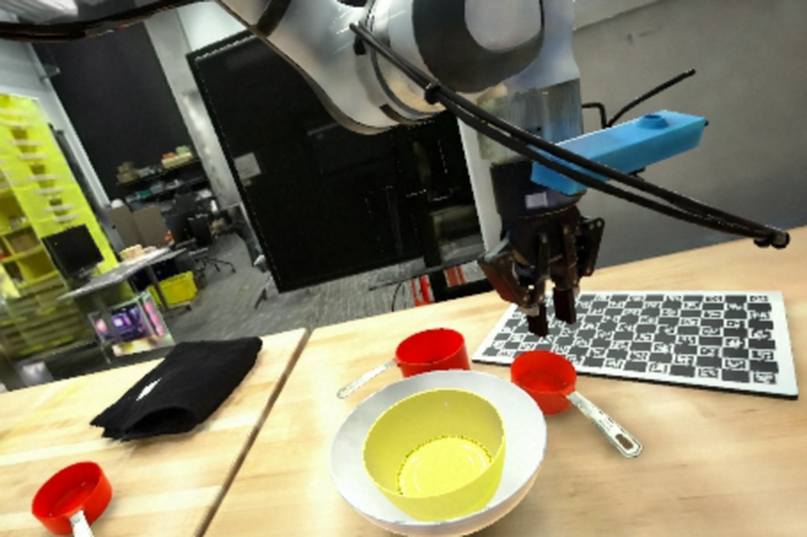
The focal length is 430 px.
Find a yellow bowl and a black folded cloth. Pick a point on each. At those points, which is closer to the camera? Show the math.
Yellow bowl: at (447, 442), depth ≈ 40.0 cm
Black folded cloth: at (169, 392), depth ≈ 63.1 cm
Depths: 40.0 < 63.1
Answer: yellow bowl
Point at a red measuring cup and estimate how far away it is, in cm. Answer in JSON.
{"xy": [552, 374], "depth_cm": 47.6}
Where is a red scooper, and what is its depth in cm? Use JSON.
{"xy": [424, 355], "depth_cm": 59.2}
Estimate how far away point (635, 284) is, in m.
0.628
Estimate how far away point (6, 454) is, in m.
0.722
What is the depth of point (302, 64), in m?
0.366
